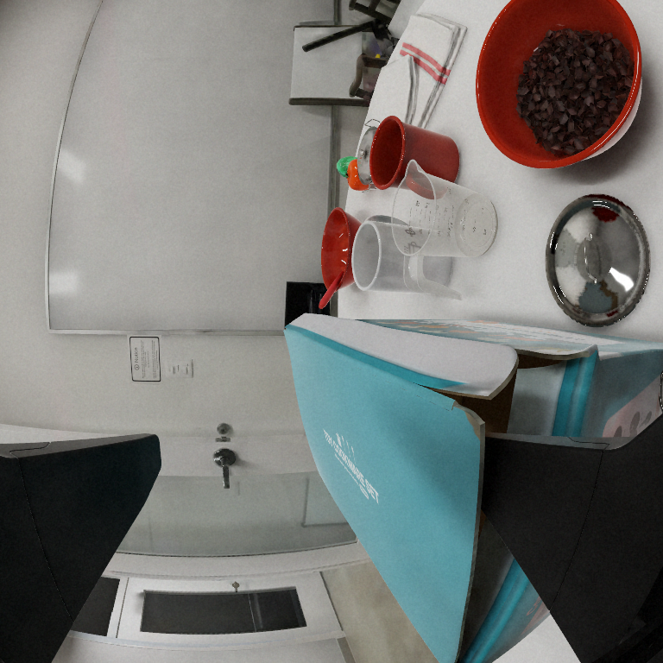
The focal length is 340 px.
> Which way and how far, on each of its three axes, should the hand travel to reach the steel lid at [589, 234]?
Right 8.4 in, then up 4.2 in, then forward 3.5 in.
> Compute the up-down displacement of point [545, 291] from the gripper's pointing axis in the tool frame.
Up 2.7 in.
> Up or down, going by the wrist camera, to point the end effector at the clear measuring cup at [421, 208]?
Up.
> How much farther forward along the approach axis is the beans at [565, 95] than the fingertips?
2.6 in.
